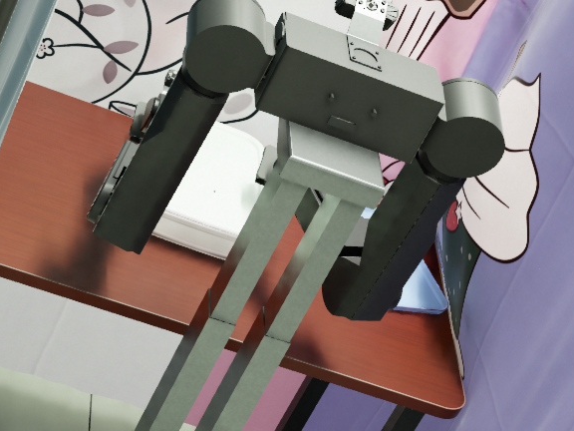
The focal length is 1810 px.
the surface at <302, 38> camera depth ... 2.67m
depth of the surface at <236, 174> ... 3.39m
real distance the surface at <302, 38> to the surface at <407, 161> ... 0.25m
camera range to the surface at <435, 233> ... 2.90m
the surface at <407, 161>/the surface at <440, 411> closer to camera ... the surface at <407, 161>
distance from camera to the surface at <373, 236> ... 2.92m
